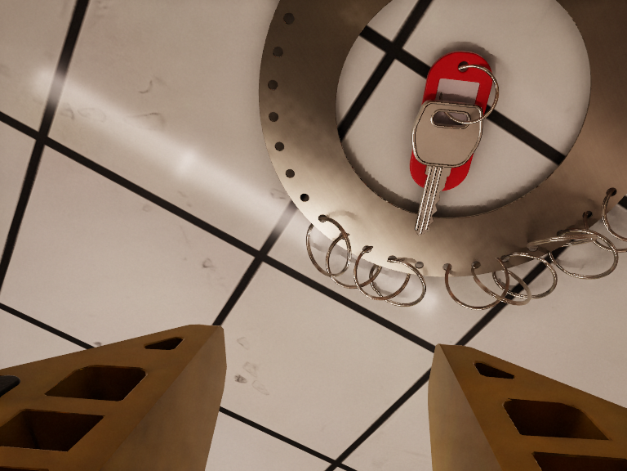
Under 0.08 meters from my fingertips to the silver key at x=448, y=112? Nope
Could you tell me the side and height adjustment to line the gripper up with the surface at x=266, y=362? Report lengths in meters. 0.036 meters left and 0.115 meters down to line up with the surface at x=266, y=362.
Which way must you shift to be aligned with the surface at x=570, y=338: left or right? I'm going with right.
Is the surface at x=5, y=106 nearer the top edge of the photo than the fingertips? Yep.
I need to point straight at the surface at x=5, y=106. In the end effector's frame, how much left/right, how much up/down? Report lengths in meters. The in-plane displacement from the gripper axis to the surface at x=5, y=106 amounts to 0.133 meters left and 0.011 meters up.
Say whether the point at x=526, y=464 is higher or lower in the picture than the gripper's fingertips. The point at x=526, y=464 is lower in the picture.
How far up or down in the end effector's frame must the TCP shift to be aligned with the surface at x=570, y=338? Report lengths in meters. In the gripper's own frame, the vertical correction needed to align with the surface at x=570, y=338 is 0.086 meters down.
